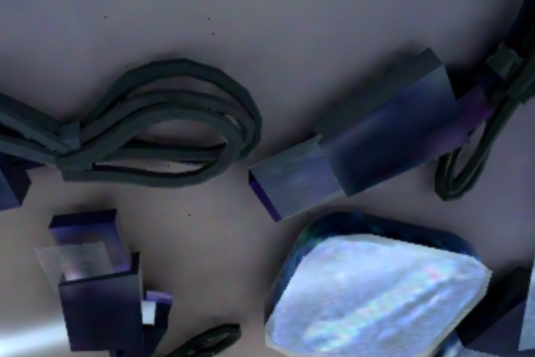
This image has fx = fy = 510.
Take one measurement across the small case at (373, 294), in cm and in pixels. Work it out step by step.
True size ≈ 4.1 cm
Endpoints: (278, 273), (465, 315)
Apparent size = √((465 - 278)² + (315 - 273)²) = 192 px
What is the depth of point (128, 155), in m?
0.085
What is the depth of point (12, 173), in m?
0.085
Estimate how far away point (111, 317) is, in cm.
10.7
